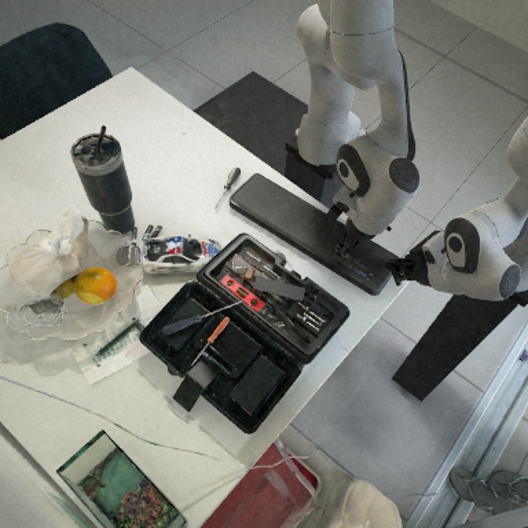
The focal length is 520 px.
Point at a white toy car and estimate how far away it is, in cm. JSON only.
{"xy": [200, 252], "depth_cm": 122.8}
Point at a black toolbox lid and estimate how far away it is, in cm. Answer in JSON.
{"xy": [238, 369], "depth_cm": 106.7}
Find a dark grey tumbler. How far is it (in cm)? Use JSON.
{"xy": [98, 190], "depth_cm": 112.0}
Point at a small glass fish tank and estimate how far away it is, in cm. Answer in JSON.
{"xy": [109, 473], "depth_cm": 99.8}
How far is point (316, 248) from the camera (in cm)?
129.4
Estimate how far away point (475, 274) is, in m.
1.011
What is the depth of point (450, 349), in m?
1.625
